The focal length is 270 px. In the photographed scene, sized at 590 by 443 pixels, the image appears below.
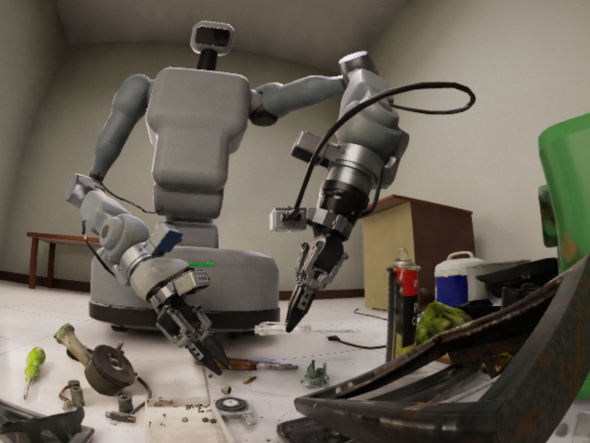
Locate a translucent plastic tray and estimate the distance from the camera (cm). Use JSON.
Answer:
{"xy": [157, 435], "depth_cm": 19.8}

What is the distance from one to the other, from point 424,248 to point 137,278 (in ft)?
4.207

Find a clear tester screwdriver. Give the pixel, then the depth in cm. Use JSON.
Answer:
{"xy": [274, 329], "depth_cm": 32.4}

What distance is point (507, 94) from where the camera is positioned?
129.8cm

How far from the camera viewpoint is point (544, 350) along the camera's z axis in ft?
0.285

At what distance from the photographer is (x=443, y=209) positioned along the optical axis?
1.405 metres

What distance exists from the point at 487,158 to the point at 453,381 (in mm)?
1724

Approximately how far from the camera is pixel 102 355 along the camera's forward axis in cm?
26.9

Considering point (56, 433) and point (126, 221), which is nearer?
point (56, 433)

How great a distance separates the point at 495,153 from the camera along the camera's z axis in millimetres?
1445

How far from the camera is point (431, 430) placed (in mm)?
89

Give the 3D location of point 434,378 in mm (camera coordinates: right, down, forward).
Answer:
(233, 251, 351)

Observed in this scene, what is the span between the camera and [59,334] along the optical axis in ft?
0.890

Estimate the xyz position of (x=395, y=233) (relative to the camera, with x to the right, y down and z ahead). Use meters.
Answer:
(0.537, 0.063, 1.380)

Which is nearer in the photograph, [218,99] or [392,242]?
[218,99]

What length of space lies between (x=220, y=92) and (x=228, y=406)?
0.747 meters

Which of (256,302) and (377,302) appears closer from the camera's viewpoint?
(256,302)

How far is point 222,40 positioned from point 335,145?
71.4 cm

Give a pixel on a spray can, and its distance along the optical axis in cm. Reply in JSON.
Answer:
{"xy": [401, 282], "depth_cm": 45.2}

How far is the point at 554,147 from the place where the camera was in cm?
22.7
